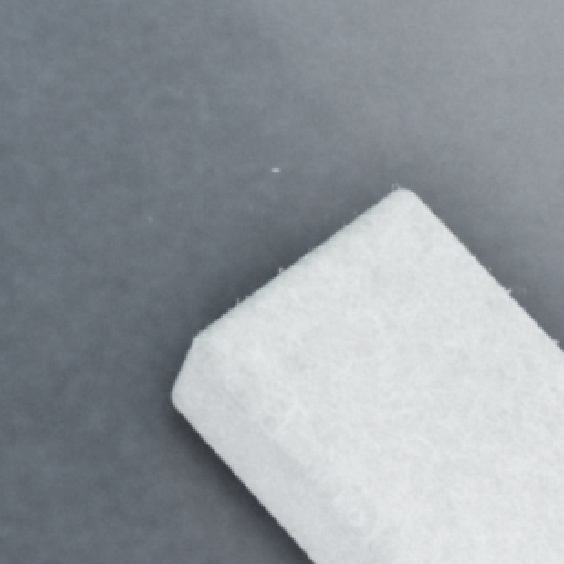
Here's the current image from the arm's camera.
**Which one is closer up, point (137, 28) or the white sponge near (555, 555)?**
the white sponge near (555, 555)

**Depth reading at point (4, 528)? Measure in inches.**
8.3 inches

**Which is closer: point (33, 94), point (468, 502)?**
point (468, 502)

**Estimate the camera's range to point (8, 84). Measure in inches.**
10.0 inches

**Which one is deeper in the image, point (238, 2) or point (130, 499)?**
point (238, 2)

